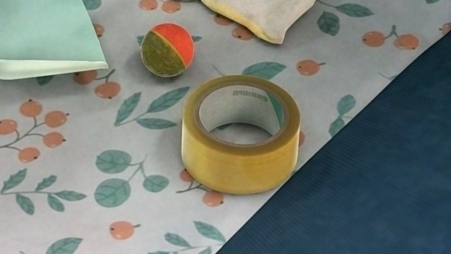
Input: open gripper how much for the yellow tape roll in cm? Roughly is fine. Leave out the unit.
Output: 10
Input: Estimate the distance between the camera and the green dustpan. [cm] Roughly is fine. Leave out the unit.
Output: 150
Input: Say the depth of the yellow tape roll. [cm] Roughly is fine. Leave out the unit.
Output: 140
